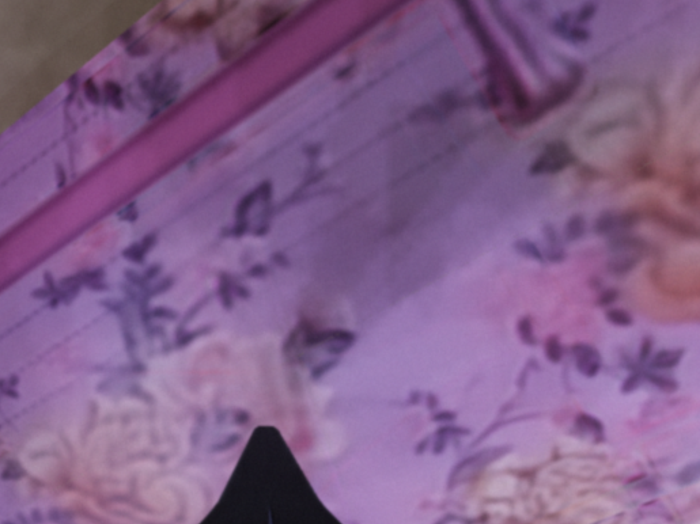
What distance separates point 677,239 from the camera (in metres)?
0.114

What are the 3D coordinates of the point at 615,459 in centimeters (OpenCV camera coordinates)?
(5.3, 4.2, 12.4)

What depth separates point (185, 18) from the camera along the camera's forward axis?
0.105m

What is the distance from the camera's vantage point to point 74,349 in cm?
11.7

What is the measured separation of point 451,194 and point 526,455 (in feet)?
0.193

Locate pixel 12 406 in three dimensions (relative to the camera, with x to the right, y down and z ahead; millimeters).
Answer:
(-85, 36, 120)

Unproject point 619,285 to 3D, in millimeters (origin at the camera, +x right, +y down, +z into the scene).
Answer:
(50, 5, 115)

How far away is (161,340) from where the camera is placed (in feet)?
0.382

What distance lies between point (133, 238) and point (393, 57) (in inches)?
2.56

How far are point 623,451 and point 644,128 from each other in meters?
0.065

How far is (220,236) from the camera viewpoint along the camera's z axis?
112 millimetres

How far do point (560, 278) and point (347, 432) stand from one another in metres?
0.054

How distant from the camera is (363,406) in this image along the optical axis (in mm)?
120

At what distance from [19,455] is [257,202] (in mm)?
90

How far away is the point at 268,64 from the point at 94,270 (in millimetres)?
59

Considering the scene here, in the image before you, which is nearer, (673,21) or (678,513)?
(673,21)

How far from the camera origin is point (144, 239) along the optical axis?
0.113 meters

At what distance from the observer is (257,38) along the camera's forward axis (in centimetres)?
10.6

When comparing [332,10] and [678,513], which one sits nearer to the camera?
[332,10]

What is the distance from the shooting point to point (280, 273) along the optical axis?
0.374 ft
